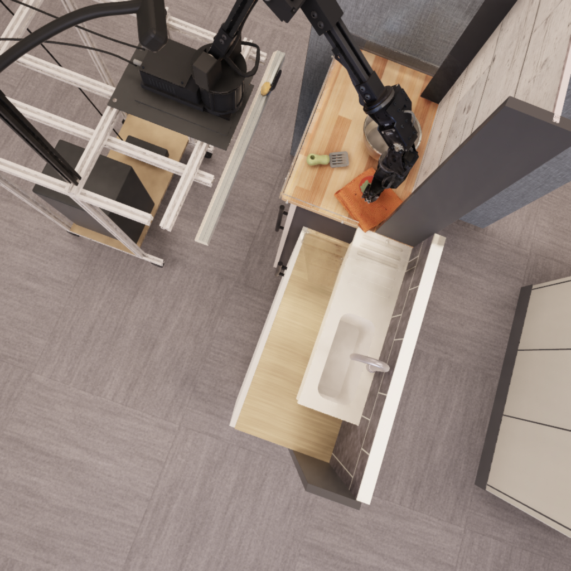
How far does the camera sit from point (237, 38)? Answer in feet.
2.0 feet
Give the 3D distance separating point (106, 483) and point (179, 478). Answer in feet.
0.7 feet
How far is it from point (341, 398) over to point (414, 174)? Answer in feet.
1.6 feet
